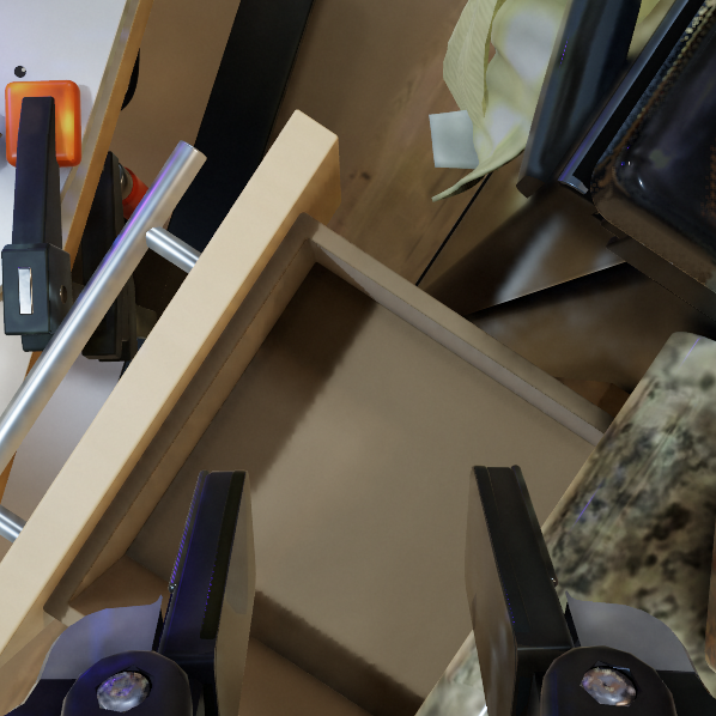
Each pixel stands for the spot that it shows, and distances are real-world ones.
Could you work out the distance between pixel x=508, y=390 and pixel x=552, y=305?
1.8 in

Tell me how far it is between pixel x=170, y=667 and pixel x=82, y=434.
42.4 in

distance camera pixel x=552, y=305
14.5 in

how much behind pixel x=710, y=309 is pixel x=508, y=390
6.0 in

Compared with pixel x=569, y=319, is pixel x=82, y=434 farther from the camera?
Yes

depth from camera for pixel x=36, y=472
43.0 in

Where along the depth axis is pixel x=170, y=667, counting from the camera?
3.1 in

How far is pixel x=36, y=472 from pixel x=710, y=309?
40.2 in

